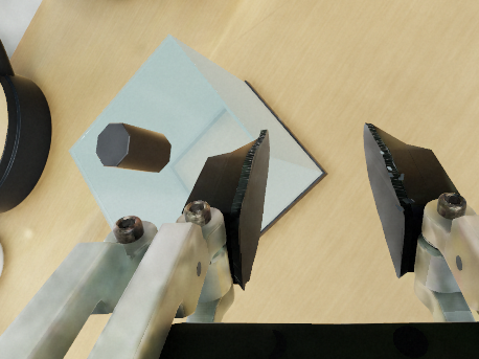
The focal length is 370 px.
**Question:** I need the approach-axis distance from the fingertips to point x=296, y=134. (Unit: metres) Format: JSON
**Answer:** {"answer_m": 0.134}

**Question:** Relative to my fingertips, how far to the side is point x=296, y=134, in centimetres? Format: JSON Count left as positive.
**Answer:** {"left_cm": 1.1}

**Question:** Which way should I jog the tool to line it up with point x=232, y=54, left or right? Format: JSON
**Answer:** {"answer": "left"}

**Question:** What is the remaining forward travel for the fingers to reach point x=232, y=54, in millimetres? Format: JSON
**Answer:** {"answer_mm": 194}

